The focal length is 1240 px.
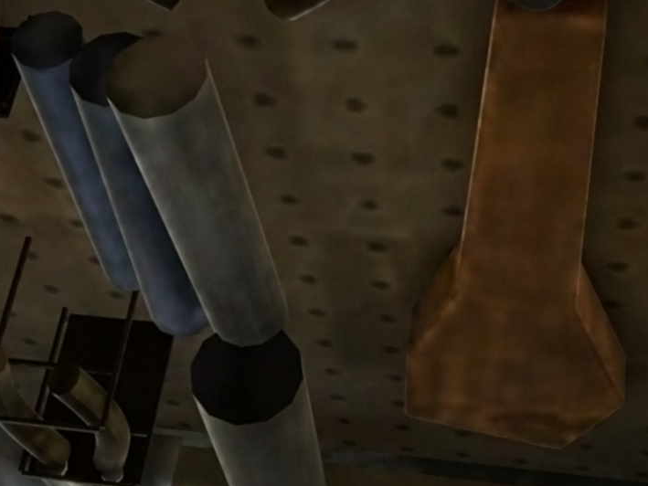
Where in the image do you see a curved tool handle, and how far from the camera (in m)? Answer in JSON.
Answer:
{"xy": [8, 404], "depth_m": 0.406}

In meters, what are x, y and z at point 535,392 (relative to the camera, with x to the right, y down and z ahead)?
(0.071, 0.051, 0.423)

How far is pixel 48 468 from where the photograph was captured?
1.476 ft

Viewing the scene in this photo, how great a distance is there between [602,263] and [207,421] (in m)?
0.133

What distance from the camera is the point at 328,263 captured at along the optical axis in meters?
0.420

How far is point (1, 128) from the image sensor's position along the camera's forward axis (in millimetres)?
377

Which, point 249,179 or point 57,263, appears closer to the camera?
point 249,179

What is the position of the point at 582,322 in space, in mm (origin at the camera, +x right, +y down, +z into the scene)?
(78, 24, 378)

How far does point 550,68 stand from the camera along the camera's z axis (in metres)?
0.277

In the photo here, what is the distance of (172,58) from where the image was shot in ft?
0.920

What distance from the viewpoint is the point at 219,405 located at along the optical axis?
1.178ft

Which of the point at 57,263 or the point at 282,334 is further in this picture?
the point at 57,263

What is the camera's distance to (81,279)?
1.503 feet

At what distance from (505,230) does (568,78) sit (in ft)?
0.221

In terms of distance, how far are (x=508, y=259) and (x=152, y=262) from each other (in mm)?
99

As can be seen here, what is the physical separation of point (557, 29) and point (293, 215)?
0.485 ft

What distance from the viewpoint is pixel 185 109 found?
27.4 cm

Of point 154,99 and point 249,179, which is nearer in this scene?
point 154,99
